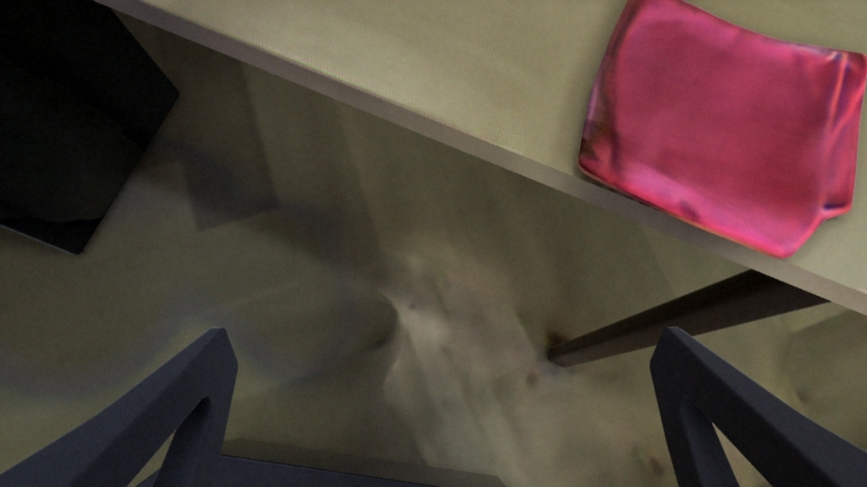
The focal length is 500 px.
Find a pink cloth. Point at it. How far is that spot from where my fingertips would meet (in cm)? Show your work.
Where the fingertips would meet: at (444, 345), depth ≈ 11.8 cm
Pink cloth: at (766, 155), depth ≈ 30.5 cm
Ahead = object depth - fingertip depth = 30.5 - 11.8 = 18.7 cm
Right of the fingertips ≈ 20.0 cm
Down from the fingertips ≈ -7.7 cm
Distance = √(ahead² + right² + down²) = √(18.7² + 20.0² + (-7.7)²) = 28.4 cm
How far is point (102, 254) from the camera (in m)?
1.075
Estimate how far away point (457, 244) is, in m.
1.085
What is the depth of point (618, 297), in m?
1.053
